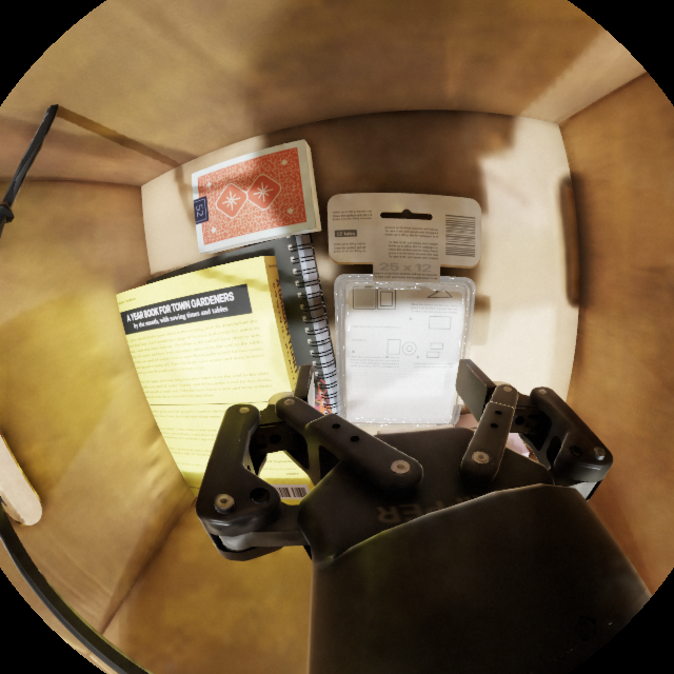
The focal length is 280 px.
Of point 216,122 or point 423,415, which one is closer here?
point 216,122

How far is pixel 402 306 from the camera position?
0.587 feet

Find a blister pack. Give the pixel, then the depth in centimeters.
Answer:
(397, 321), 18.3 centimeters

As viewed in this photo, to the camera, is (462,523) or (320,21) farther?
(320,21)

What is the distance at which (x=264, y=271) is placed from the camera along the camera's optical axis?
0.546ft

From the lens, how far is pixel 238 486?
70mm

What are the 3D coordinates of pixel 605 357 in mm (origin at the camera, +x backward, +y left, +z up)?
(-145, -205, -16)

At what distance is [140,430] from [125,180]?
8.51 inches

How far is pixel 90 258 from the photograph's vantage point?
0.150m

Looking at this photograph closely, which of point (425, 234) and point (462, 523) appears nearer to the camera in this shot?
point (462, 523)

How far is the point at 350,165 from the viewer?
173mm

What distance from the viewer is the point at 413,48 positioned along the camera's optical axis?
8.3 cm

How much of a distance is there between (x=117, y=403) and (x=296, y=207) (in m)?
0.201

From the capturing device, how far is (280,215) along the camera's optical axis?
173mm

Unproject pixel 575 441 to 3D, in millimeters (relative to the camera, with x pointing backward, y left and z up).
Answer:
(-72, -87, -38)

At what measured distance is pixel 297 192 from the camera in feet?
0.550

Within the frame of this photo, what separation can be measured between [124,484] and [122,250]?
194 mm

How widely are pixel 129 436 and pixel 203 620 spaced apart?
0.505 feet
